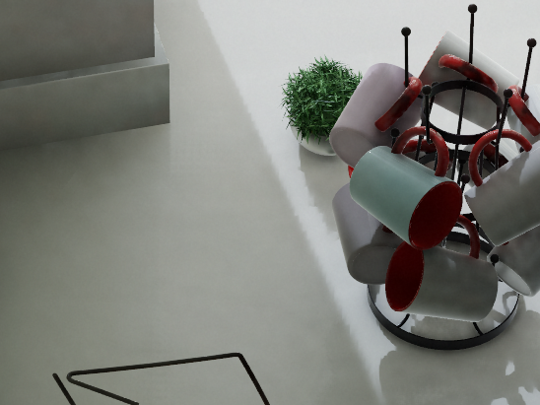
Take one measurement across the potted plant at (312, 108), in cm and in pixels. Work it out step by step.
Physical size ≈ 11.7 cm
Endpoints: (300, 144), (330, 60)
Apparent size = √((330 − 300)² + (144 − 60)²) = 89 px
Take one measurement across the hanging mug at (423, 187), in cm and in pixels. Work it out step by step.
Physical size ≈ 12.7 cm
Endpoints: (373, 148), (459, 216)
Apparent size = √((459 − 373)² + (216 − 148)²) = 110 px
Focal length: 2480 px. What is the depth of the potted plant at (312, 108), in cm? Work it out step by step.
Depth = focal length × physical size ÷ apparent size = 2480 × 11.7 ÷ 89 = 326.0 cm
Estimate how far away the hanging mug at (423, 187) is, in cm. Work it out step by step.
Depth = focal length × physical size ÷ apparent size = 2480 × 12.7 ÷ 110 = 286.3 cm
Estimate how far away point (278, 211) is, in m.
3.192
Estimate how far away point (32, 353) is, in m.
3.006
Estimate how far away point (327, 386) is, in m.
2.993
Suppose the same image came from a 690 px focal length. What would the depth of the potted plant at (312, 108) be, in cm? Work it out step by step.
Depth = focal length × physical size ÷ apparent size = 690 × 11.7 ÷ 89 = 90.7 cm
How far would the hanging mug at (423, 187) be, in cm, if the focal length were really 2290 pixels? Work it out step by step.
Depth = focal length × physical size ÷ apparent size = 2290 × 12.7 ÷ 110 = 264.4 cm
